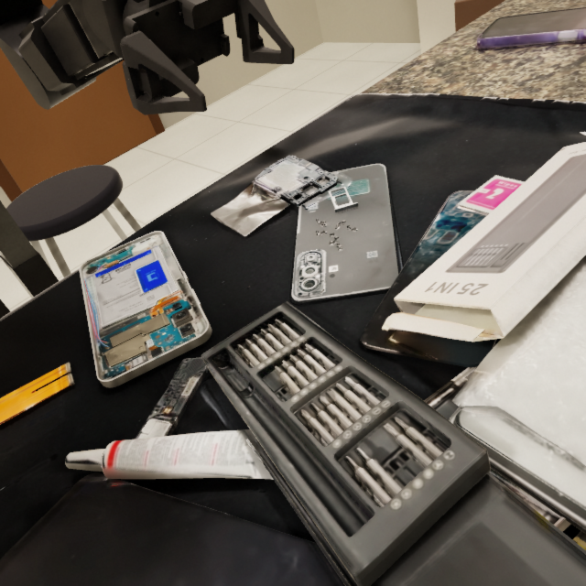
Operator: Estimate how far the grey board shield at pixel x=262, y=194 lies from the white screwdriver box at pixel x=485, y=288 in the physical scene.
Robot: Approximately 9.9 inches.
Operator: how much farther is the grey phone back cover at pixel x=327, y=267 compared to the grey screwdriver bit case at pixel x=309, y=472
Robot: It's 5.3 inches deeper.
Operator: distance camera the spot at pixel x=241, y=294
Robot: Looks like 14.1 inches.
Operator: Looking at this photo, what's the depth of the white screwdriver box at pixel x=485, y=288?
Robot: Estimated at 9.1 inches.
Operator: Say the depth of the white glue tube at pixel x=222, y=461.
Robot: 9.5 inches or so.
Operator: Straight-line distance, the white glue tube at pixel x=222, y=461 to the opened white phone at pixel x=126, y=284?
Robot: Somewhere around 7.9 inches.
